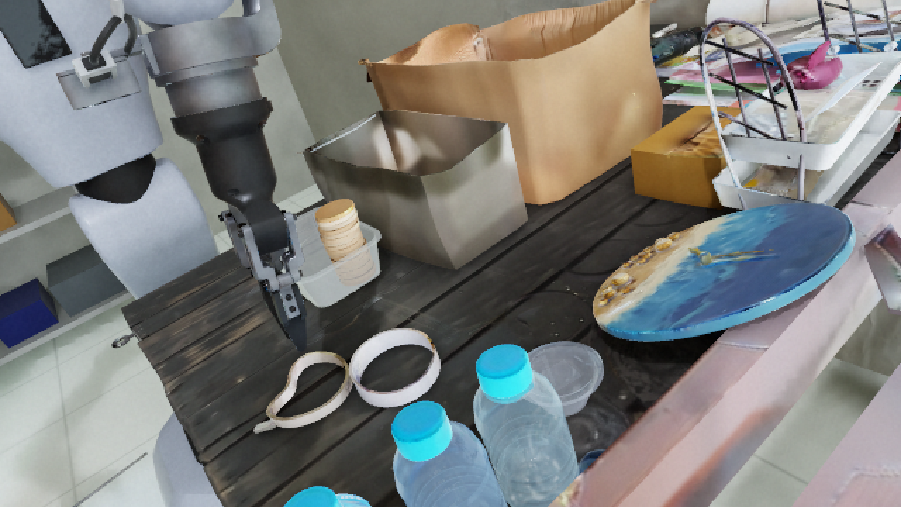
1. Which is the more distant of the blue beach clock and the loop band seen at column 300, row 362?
the loop band
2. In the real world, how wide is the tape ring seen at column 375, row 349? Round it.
3 inches
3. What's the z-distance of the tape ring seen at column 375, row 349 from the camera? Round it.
22 inches
